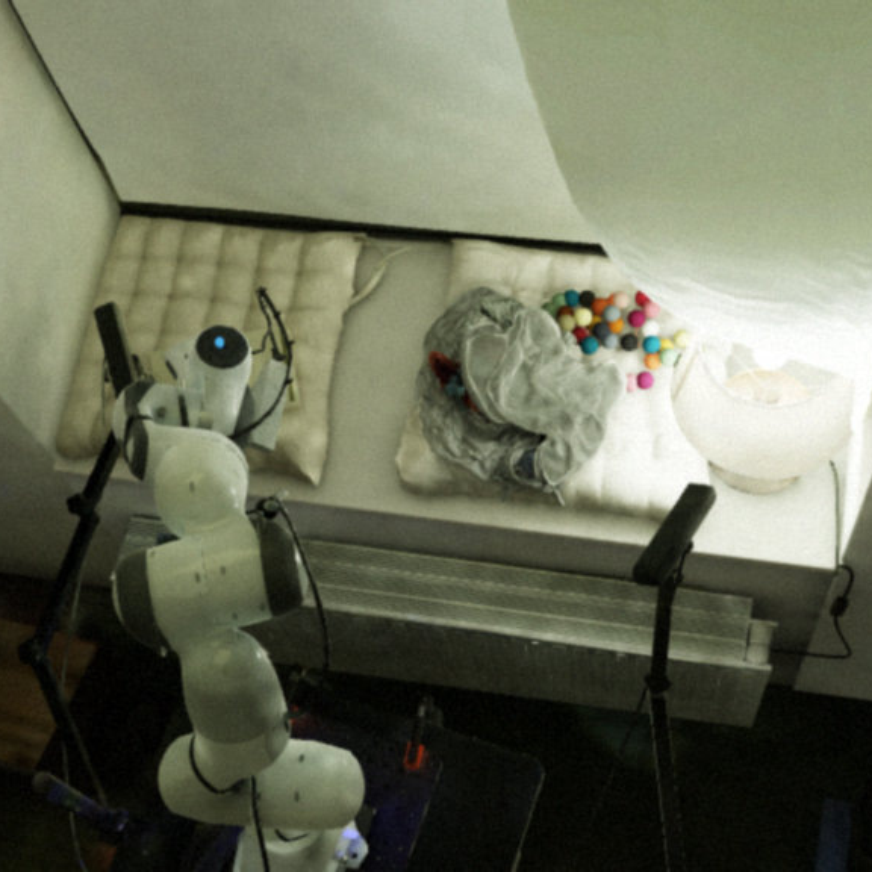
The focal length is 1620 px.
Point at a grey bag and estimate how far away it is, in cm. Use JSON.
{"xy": [532, 379], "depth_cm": 240.0}
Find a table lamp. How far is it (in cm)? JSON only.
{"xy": [733, 421], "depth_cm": 215.0}
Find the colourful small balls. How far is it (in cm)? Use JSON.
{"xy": [609, 339], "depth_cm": 245.9}
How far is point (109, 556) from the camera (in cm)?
311.9
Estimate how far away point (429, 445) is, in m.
2.476
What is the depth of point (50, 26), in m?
2.279
